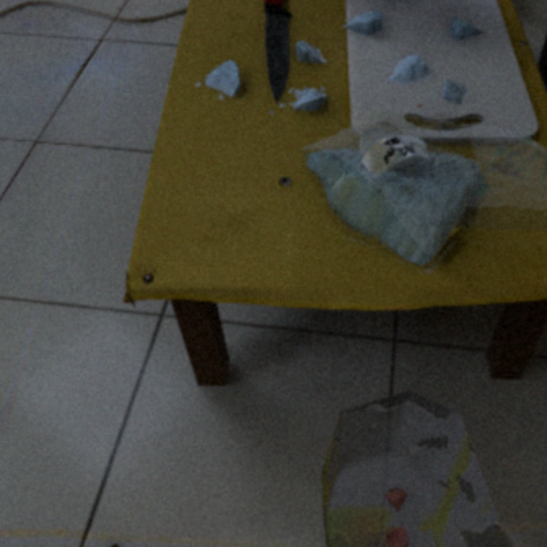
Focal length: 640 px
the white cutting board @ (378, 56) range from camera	30.2 inches
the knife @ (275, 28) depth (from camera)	32.2 inches
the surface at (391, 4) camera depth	33.0 inches
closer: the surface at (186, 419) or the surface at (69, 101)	the surface at (186, 419)
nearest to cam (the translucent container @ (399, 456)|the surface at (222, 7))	the translucent container @ (399, 456)
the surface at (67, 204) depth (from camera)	38.8 inches
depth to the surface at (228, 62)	29.8 inches
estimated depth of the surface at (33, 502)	28.2 inches
